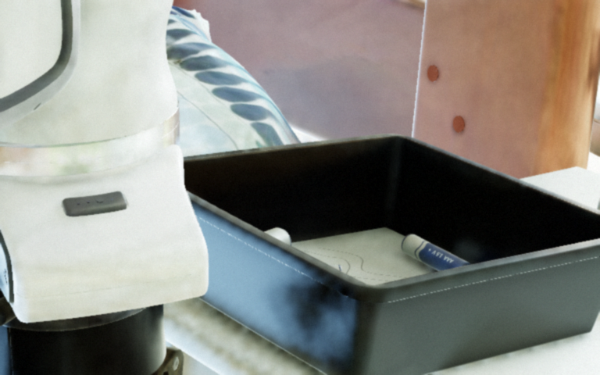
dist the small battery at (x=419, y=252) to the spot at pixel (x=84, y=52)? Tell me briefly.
approx 279 millimeters
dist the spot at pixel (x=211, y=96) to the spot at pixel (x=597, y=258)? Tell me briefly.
approx 325 millimeters
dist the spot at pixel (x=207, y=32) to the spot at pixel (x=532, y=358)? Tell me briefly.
approx 502 millimeters
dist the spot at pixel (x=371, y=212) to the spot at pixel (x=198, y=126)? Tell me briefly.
approx 144 millimeters
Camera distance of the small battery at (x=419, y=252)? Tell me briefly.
Around 745 millimeters.
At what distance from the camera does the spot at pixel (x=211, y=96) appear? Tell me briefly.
924 millimeters, roughly.
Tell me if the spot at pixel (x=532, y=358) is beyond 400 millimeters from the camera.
yes
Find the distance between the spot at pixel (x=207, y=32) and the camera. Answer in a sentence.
The spot at pixel (x=207, y=32) sits about 1099 millimeters away.
